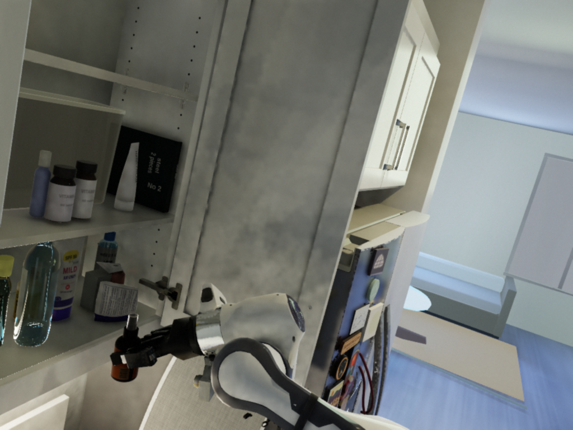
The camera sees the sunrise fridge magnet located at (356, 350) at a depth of 1144 millimetres.
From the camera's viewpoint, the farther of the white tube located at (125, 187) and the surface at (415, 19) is the surface at (415, 19).
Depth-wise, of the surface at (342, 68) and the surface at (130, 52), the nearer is the surface at (342, 68).
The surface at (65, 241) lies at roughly 996 millimetres from the camera.
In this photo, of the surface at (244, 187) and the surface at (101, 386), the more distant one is the surface at (101, 386).
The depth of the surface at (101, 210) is 1031 millimetres.
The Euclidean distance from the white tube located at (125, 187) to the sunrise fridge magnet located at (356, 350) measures 666 millimetres.
